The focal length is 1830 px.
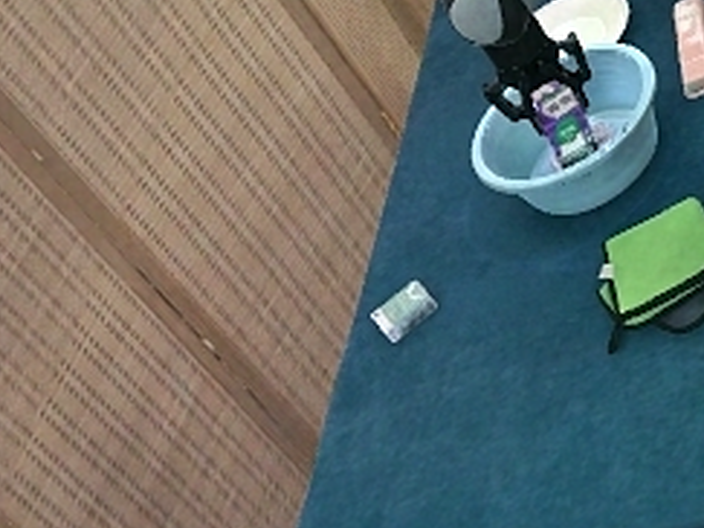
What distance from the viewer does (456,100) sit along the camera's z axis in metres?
2.628

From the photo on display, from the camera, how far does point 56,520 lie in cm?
274.9

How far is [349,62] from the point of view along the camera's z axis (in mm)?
3127

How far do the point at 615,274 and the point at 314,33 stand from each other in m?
1.079

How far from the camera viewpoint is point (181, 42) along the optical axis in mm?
2923

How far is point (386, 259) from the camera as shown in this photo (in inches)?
96.42

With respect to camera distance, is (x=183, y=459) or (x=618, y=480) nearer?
(x=618, y=480)

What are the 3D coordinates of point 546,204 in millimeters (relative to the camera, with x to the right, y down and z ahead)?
(243, -75, 2283)

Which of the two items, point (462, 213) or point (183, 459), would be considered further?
point (183, 459)

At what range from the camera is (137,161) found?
291.3 cm

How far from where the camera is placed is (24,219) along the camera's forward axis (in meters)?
2.777

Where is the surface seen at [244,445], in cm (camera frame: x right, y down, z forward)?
(-18.0, 30.5, 309.2)

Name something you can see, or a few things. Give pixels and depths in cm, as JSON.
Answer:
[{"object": "green towel", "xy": [696, 259], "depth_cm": 206.6}, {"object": "pink long case", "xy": [693, 21], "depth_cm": 239.6}]

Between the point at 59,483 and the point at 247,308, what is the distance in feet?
1.593

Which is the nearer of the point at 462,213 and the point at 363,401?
the point at 363,401

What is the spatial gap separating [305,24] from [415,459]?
3.679 ft

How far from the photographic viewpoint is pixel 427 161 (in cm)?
256.0

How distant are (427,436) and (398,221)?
16.99 inches
